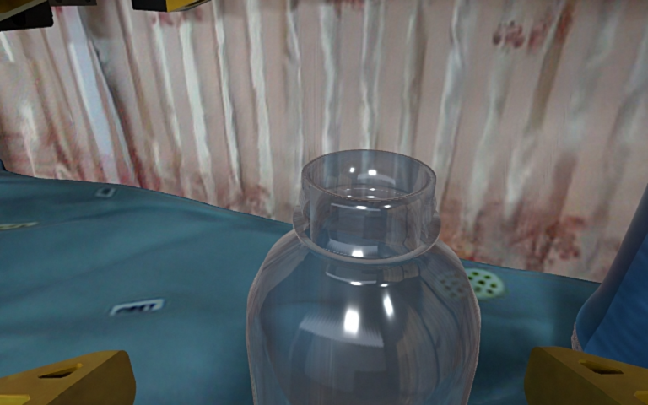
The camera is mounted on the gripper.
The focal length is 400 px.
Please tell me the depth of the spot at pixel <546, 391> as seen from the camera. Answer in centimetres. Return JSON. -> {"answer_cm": 8.4}
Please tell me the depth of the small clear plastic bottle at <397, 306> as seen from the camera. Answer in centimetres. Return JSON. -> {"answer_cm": 6.9}
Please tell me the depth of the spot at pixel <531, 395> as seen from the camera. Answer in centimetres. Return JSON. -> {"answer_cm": 9.0}
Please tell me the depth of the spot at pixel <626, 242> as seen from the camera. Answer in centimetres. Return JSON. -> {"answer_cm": 15.3}
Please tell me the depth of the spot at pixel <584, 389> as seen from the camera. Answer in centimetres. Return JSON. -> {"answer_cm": 7.2}
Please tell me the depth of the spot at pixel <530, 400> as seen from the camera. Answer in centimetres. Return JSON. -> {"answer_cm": 9.0}
